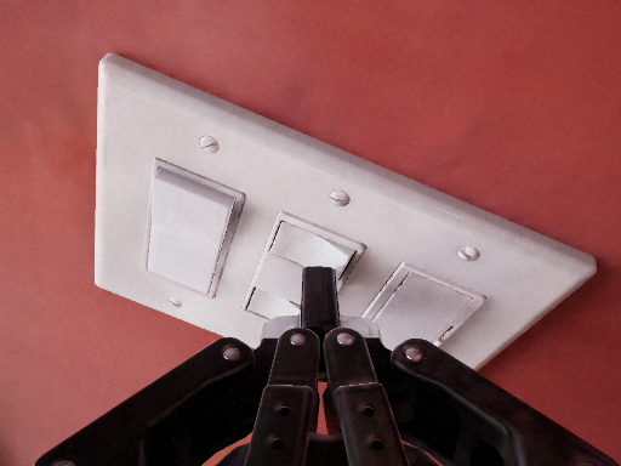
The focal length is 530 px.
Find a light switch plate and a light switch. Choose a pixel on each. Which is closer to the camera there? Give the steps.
Light switch plate: at (380, 228), depth ≈ 17.6 cm
Light switch: at (193, 261), depth ≈ 20.9 cm
Compare the depths: 17.6 < 20.9
Closer: light switch plate
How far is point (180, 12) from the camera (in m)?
0.149
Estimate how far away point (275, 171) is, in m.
0.170
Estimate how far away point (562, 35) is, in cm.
12.8
